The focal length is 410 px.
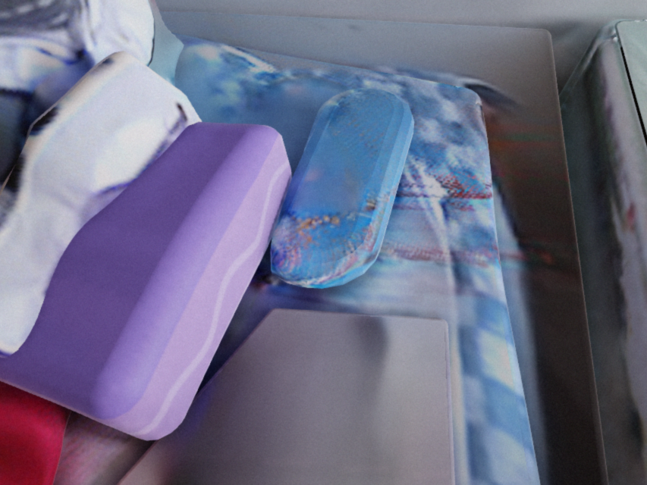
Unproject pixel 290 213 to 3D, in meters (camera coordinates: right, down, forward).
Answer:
(-0.018, -0.016, 0.220)

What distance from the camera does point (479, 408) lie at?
18.5 centimetres

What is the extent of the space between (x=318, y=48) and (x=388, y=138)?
17.1 cm

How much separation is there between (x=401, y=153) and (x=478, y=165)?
0.057 m

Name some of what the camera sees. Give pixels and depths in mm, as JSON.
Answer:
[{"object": "purple container", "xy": [111, 316], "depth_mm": 150}, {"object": "blue glasses case", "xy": [337, 161], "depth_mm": 238}]

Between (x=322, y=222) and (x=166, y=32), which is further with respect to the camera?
(x=166, y=32)

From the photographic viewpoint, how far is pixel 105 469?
0.594ft

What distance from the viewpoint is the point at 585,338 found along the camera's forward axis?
210 millimetres

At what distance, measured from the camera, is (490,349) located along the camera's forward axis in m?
0.199

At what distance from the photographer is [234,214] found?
0.583ft

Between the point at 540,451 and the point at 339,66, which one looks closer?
the point at 540,451

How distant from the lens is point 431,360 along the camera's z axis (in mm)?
193

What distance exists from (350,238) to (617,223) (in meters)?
0.177

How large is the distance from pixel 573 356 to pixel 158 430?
0.195 metres

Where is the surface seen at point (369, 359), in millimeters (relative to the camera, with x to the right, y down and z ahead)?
(22, 55, 195)

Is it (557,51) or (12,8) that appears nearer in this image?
(12,8)

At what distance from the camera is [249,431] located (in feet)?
0.594

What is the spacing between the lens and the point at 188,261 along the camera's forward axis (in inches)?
6.31
